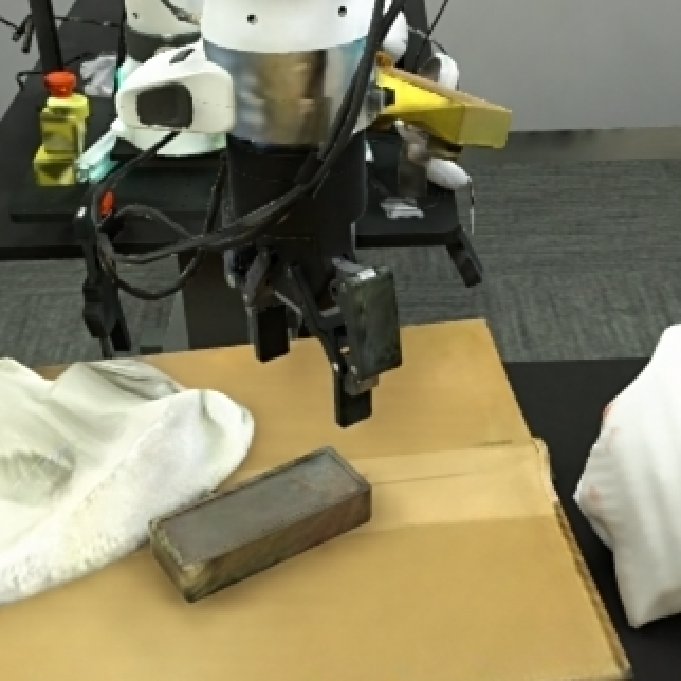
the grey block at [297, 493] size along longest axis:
13.5 centimeters
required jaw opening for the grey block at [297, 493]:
5.7 centimeters
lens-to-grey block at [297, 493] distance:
70.8 centimeters
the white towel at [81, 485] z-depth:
72.6 centimeters
